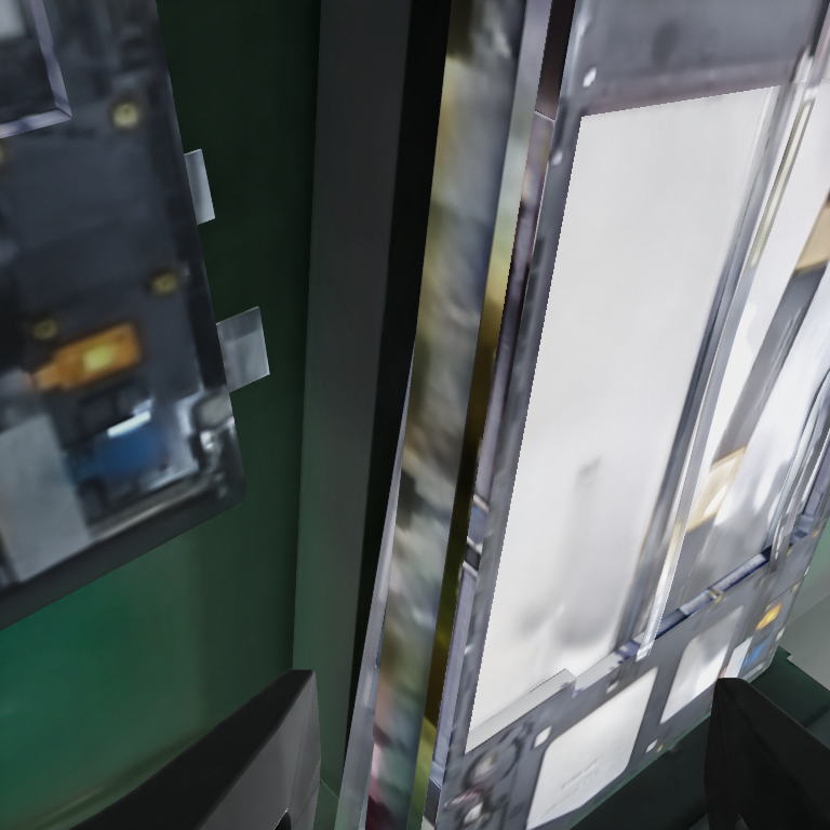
The surface at (297, 256) vs. the surface at (174, 222) — which is nearer the gripper? surface at (174, 222)
